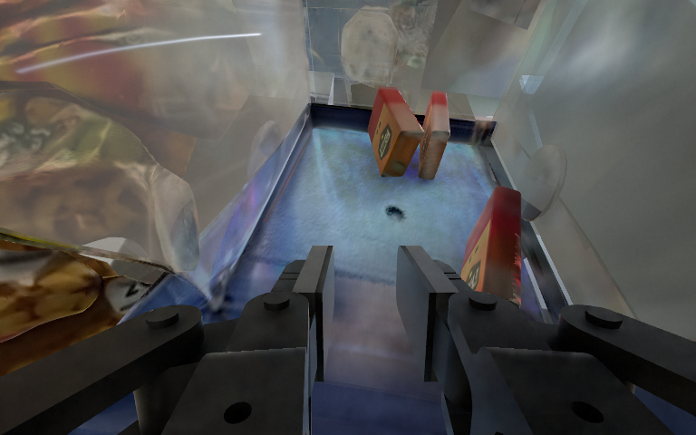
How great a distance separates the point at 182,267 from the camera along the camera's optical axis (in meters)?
0.096

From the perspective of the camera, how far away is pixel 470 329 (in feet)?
0.167

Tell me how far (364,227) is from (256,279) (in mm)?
61

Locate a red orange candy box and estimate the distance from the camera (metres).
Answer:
(385, 131), 0.205 metres

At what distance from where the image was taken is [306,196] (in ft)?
0.618

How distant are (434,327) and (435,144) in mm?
141

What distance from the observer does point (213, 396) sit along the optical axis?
0.031 metres

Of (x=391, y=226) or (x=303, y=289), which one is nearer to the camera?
(x=303, y=289)

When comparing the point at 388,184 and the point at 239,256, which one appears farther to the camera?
the point at 388,184

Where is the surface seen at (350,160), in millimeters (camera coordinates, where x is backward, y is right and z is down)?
(-222, 2, -40)

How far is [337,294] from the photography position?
0.433 feet

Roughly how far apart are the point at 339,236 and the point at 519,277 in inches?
3.37

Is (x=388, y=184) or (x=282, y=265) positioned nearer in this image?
(x=282, y=265)

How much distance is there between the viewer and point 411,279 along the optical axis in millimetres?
83

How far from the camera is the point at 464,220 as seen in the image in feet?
0.561

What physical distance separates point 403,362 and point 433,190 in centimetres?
11.1

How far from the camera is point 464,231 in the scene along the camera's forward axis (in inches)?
6.47

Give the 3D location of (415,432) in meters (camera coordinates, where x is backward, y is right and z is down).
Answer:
(-0.093, 0.020, 0.064)
